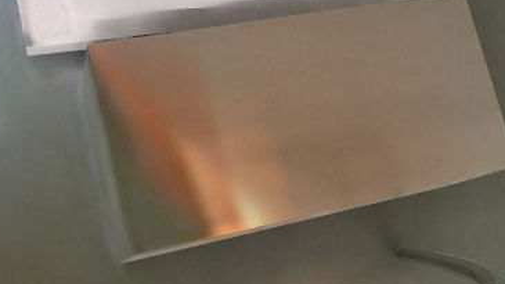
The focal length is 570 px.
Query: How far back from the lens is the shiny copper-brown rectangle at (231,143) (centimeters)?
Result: 20.2 centimetres or so.
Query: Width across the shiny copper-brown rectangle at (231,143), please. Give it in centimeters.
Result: I'd put it at 7.6 centimetres.
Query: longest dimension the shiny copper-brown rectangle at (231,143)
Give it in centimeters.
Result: Somewhere around 16.0 centimetres.
